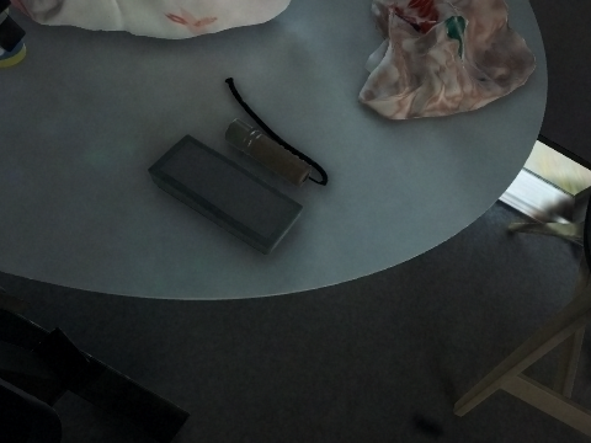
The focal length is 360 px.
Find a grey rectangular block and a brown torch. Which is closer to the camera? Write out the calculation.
Grey rectangular block: at (191, 166), depth ≈ 31.4 cm
Brown torch: at (273, 155), depth ≈ 34.8 cm
Compare the depths: 31.4 < 34.8
Answer: grey rectangular block
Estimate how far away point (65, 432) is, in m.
0.805
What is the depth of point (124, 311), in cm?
93.2
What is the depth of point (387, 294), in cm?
114.2
